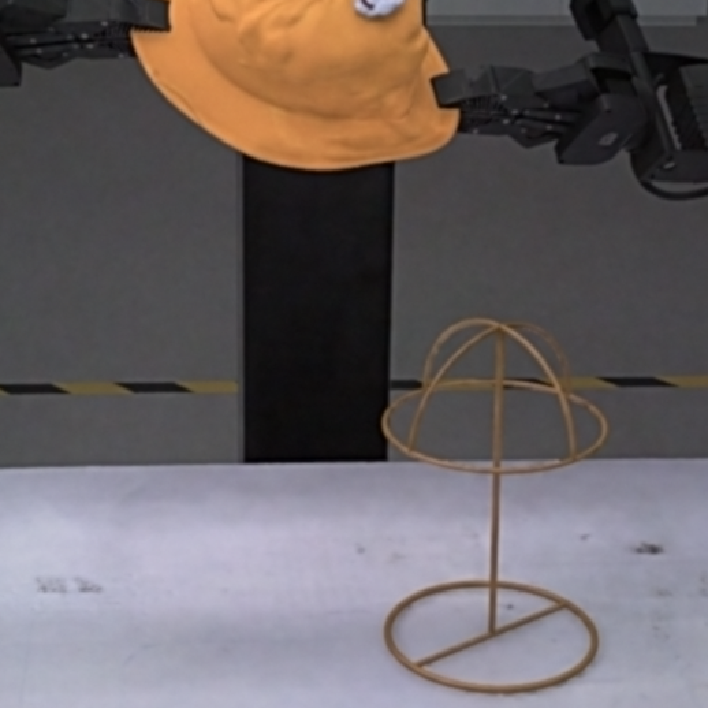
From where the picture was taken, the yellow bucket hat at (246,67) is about 1.4 metres away.
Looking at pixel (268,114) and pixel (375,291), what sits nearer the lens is pixel (268,114).
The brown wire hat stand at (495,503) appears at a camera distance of 1.5 metres.
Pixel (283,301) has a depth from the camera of 2.0 metres.
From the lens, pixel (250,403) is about 2.0 metres away.
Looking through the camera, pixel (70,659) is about 1.5 metres away.
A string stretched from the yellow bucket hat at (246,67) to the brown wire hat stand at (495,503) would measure 0.4 metres.
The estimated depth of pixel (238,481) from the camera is 1.8 metres.
